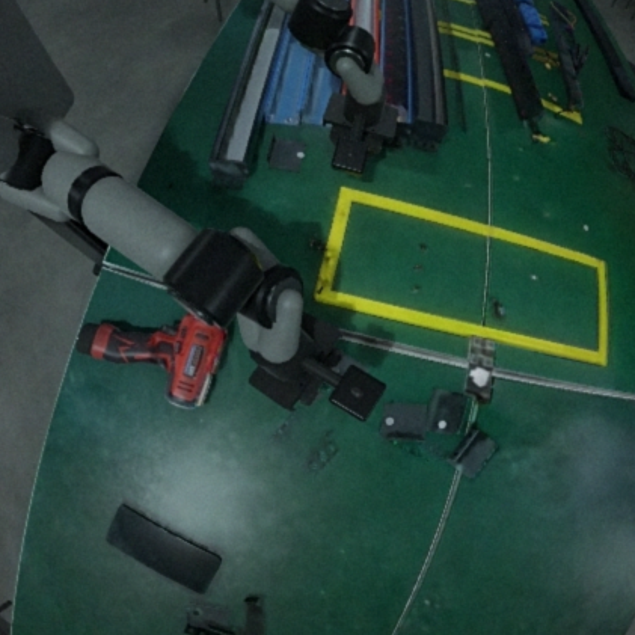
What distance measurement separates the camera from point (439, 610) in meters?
0.461

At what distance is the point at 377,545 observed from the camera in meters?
0.478

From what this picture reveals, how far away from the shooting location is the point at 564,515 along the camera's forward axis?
1.635 ft

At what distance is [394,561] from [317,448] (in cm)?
21.6

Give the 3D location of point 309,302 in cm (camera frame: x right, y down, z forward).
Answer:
(-1.1, -2.1, 54.2)

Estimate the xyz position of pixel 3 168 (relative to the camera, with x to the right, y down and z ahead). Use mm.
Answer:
(-316, -141, 267)

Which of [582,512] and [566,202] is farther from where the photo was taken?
[566,202]

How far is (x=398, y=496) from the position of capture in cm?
49.4

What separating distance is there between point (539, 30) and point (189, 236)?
3.457 ft

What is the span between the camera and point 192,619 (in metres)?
0.427

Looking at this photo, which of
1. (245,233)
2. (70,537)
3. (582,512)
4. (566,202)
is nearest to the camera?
(245,233)

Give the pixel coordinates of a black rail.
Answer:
[430, 58]

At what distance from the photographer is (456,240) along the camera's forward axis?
0.579m

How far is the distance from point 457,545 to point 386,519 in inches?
5.09

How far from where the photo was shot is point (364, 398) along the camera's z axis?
0.352 m

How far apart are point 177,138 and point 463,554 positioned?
2.738 feet

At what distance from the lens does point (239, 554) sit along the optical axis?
46.1 cm

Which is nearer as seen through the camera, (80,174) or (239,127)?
(80,174)
